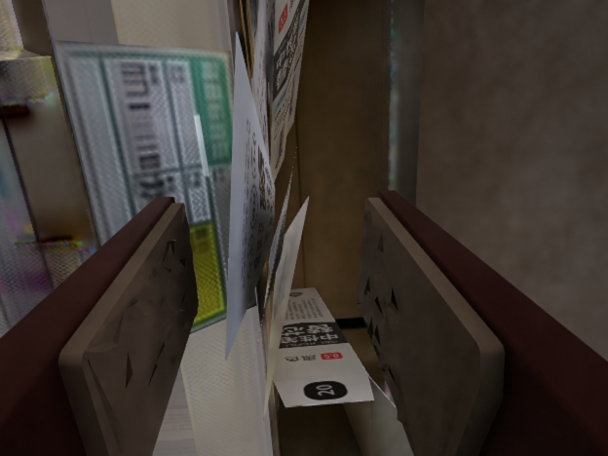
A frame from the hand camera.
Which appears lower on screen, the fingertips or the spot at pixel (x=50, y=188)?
the fingertips
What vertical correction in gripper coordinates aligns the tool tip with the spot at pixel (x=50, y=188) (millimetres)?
down by 22
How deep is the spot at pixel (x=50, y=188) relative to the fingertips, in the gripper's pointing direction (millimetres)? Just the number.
112
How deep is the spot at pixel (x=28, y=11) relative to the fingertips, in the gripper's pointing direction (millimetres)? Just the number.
177
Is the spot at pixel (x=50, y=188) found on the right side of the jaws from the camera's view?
no
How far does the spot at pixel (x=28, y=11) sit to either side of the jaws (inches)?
left by 5
